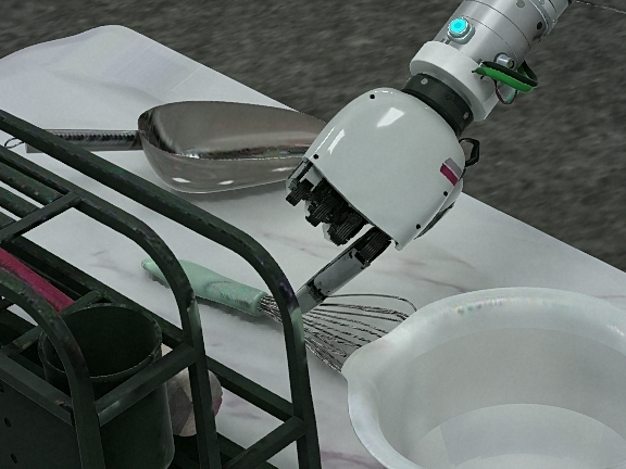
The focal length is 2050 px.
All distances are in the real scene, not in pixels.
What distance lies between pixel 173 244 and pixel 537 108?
1618mm

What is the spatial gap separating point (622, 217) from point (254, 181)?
1.320 meters

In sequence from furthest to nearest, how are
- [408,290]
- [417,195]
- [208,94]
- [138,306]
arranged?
1. [208,94]
2. [408,290]
3. [417,195]
4. [138,306]

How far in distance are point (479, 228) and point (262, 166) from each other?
0.186 m

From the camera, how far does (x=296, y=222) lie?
167.0cm

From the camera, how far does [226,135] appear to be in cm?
176.1

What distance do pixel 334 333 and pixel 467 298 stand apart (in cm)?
21.6

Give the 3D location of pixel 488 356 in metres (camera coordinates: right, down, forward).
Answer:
(0.116, 0.081, 1.352)

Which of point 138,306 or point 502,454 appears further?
point 502,454

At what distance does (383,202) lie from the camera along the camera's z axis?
1336 mm

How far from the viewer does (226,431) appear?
57.04 inches

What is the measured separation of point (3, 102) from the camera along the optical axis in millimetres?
1870

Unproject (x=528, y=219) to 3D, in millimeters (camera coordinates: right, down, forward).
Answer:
(308, -21, 2929)

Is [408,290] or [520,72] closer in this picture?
[520,72]

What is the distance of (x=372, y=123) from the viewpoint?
1.342 metres

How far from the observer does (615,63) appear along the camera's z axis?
3292mm

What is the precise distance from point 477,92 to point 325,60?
2029 millimetres

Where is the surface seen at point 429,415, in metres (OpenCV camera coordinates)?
(0.077, 0.119, 1.346)

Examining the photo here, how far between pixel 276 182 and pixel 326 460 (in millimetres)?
369

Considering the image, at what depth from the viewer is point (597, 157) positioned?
10.026ft

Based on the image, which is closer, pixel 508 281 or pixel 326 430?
pixel 326 430

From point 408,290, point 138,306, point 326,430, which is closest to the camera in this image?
point 138,306

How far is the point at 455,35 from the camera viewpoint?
1.349 metres
